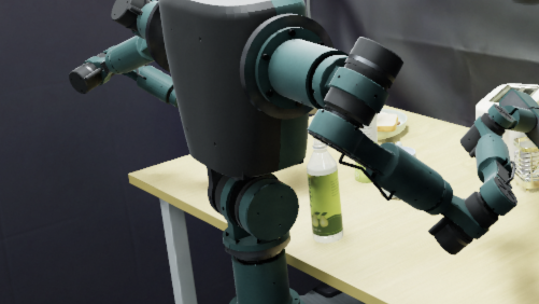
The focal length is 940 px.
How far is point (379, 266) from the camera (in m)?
1.786
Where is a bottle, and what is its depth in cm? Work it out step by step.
Location: (327, 169)
Edges: (308, 191), (339, 189)
Span in the image = √((339 - 308)² + (191 - 189)²) = 31 px
True span ≈ 6.2 cm
Depth = focal length · true span / span in the image = 940 · 6.2 / 31 = 188.0 cm
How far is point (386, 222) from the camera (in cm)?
197.7
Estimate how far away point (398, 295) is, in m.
1.673
